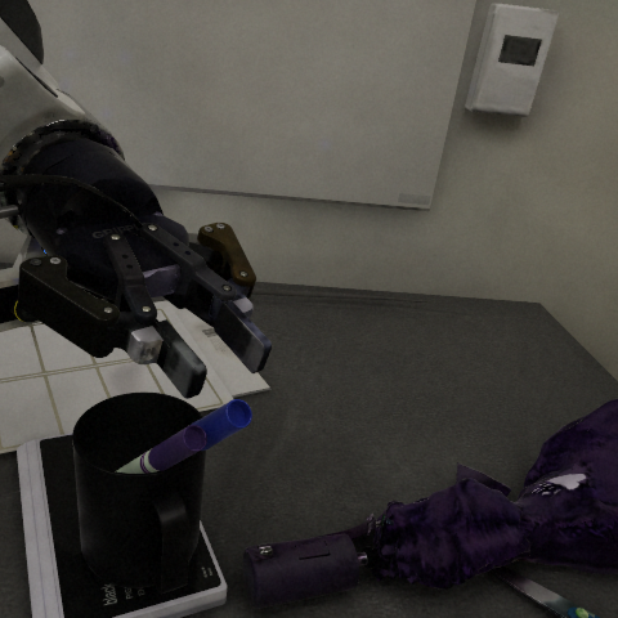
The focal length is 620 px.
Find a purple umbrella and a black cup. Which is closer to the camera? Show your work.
Purple umbrella: at (596, 480), depth ≈ 48.4 cm
Black cup: at (131, 536), depth ≈ 37.5 cm
Compare the depths: 37.5 < 48.4
Answer: black cup
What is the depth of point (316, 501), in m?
0.519
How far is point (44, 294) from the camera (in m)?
0.311
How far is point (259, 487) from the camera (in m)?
0.527
